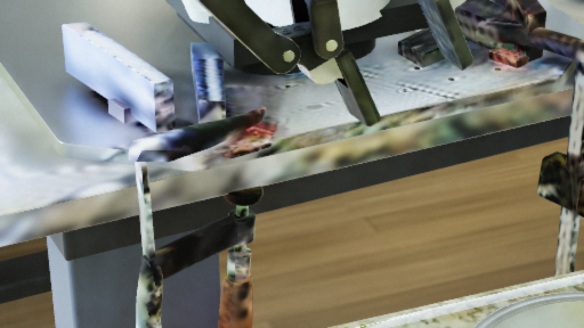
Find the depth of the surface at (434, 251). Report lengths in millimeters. 2573 millimetres
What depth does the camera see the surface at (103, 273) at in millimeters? 1137 millimetres
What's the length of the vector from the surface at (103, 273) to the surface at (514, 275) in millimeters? 1465 millimetres
